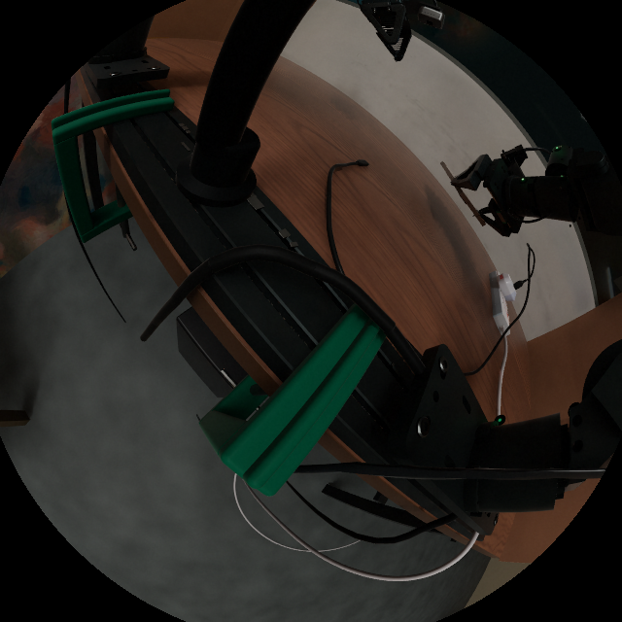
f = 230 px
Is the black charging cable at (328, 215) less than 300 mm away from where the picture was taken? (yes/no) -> yes
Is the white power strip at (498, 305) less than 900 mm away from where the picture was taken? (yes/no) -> yes
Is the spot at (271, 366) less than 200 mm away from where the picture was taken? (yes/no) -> yes
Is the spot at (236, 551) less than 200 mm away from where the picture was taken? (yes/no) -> no
